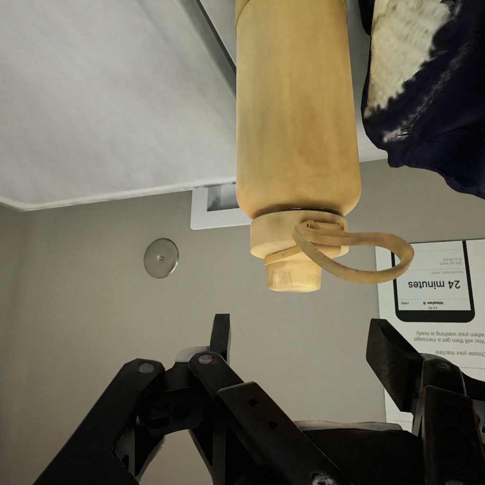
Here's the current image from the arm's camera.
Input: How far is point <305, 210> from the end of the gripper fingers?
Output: 8.5 cm
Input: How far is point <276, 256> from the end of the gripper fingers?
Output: 7.7 cm
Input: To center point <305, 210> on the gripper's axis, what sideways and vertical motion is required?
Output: 1.5 cm to the right, then 5.0 cm up
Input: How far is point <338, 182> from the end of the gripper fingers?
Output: 10.2 cm
